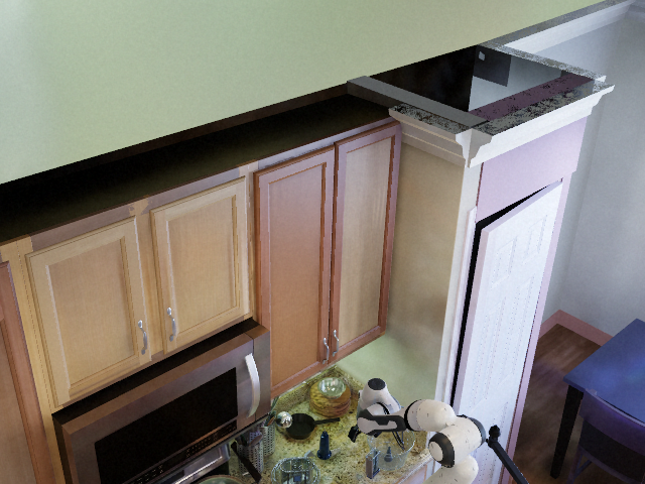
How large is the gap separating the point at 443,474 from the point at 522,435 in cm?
234.0

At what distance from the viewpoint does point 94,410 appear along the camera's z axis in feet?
7.78

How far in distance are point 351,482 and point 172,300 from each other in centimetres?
134.5

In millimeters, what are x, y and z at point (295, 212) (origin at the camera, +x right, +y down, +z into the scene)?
(-93, -104, 2730)

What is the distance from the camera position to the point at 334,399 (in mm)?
3680

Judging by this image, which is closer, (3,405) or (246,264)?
(3,405)

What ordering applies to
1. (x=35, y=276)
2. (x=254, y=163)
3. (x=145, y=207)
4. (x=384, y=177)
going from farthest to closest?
1. (x=384, y=177)
2. (x=254, y=163)
3. (x=145, y=207)
4. (x=35, y=276)

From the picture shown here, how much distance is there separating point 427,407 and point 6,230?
149.2cm

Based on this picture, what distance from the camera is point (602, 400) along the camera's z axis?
153.85 inches

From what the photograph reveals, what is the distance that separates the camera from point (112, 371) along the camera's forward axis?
7.989 ft

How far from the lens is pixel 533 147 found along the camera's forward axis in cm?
310.6

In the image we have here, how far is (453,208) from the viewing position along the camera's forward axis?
2.93 metres

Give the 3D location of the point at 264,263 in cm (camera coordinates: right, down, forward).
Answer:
(-20.0, 7.5, 271.0)

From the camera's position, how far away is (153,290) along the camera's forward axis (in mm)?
2436

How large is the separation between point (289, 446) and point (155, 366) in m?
1.17

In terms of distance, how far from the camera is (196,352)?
2.63 m

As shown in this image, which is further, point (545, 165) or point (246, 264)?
point (545, 165)
